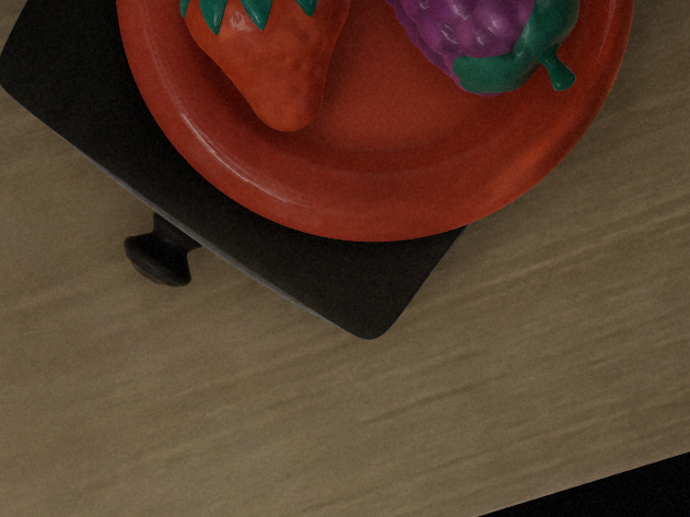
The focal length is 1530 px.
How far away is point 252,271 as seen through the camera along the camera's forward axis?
44.4 cm

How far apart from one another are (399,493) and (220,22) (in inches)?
7.34

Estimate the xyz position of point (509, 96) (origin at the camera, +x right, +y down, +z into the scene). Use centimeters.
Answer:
(4.7, -4.6, 43.4)

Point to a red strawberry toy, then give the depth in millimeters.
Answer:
(279, 6), 393 millimeters

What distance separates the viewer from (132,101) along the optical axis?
440mm

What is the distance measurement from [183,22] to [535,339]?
16.4 cm

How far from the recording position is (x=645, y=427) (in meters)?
0.51

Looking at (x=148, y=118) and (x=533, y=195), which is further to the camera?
(x=533, y=195)

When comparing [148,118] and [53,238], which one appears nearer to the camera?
[148,118]

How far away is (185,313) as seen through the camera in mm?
509

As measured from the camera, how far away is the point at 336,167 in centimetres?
42.9

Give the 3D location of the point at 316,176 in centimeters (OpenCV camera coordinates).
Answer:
(-0.8, -2.3, 42.8)

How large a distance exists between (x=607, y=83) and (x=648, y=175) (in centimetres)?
8.2

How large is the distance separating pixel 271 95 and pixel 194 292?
113 millimetres

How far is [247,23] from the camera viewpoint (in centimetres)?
39.5

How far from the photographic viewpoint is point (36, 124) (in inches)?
19.99

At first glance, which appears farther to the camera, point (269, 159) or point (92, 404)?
point (92, 404)

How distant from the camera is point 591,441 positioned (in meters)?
0.51

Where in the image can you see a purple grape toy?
(503,22)
